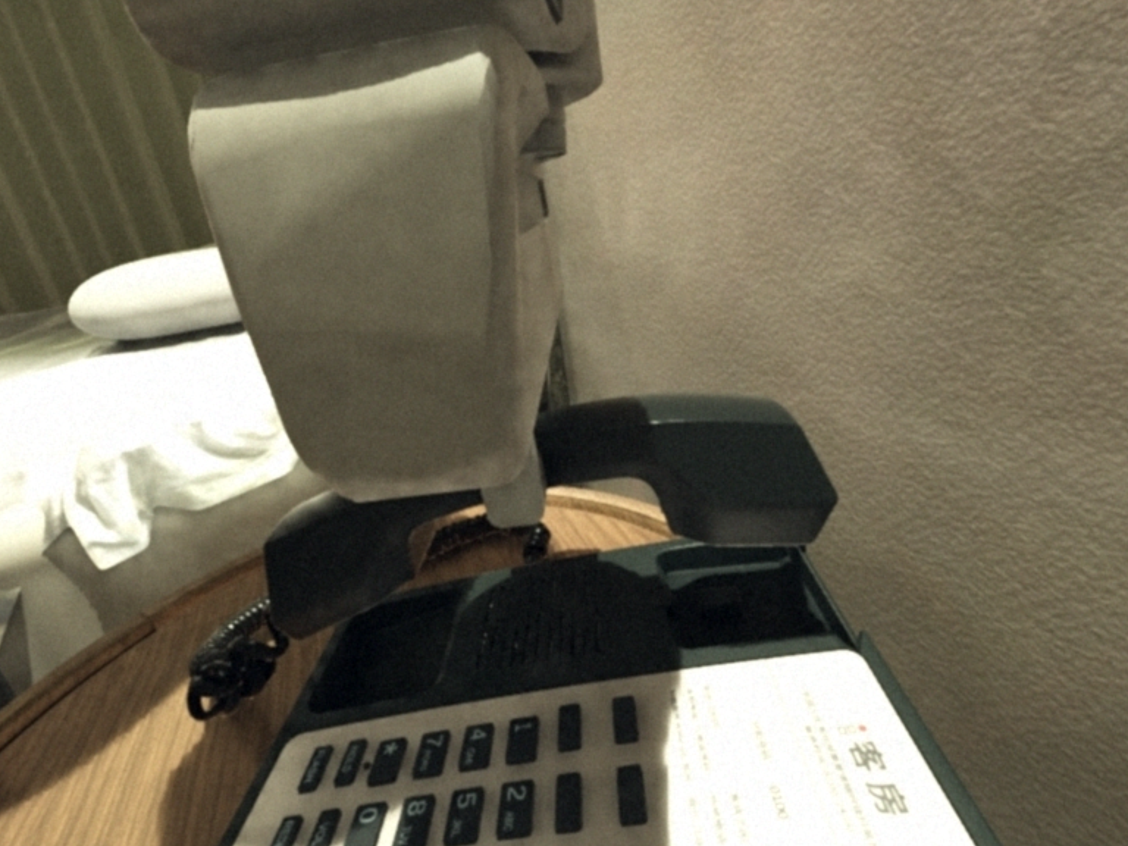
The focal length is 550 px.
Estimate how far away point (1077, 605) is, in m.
0.202
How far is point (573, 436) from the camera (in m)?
0.179
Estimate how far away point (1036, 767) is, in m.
0.233
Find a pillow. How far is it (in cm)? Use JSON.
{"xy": [179, 298], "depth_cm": 90.8}
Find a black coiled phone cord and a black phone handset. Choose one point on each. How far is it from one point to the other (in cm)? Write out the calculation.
Black coiled phone cord: at (237, 663), depth ≈ 20.4 cm
Black phone handset: at (705, 445), depth ≈ 17.5 cm
Offset across the image ≈ 18.6 cm
Depth offset = 20.4 - 17.5 = 2.9 cm
Distance = √(offset across the image² + depth offset²) = √(18.6² + 2.9²) = 18.8 cm
